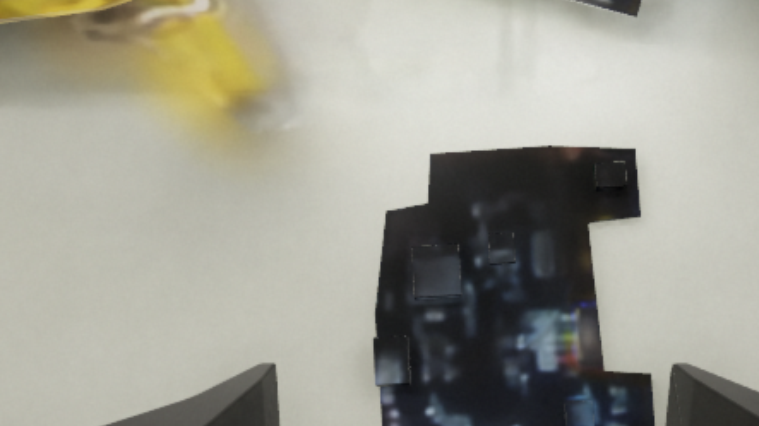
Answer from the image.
In the tool frame, the black circuit board located at x=523, y=278 is offset from the fingertips by 1.1cm to the right, 0.4cm up and 3.7cm forward.
